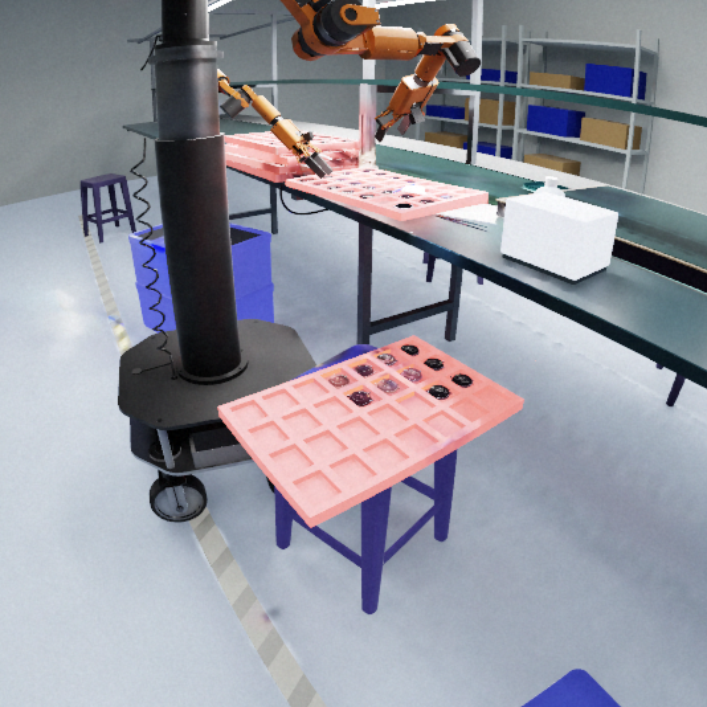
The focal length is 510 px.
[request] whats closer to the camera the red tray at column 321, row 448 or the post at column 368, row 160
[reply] The red tray.
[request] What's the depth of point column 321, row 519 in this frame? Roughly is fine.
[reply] 73 cm.
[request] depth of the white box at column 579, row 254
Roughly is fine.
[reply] 78 cm.
